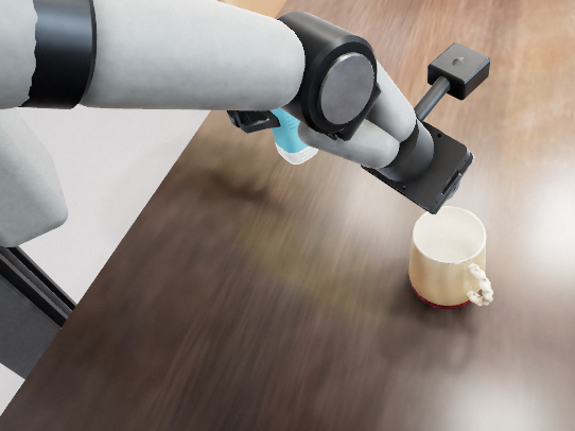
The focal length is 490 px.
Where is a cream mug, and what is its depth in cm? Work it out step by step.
Location: (446, 242)
Opposite edges: (450, 206), (450, 305)
Span in pixels = 305 - 206 = 99 px
Physical span ≈ 11.8 cm
Distance = focal length · physical span / span in pixels = 490 · 11.8 / 99 = 58.4 cm
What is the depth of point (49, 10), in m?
0.182
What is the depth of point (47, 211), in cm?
62.5
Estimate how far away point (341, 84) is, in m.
0.301
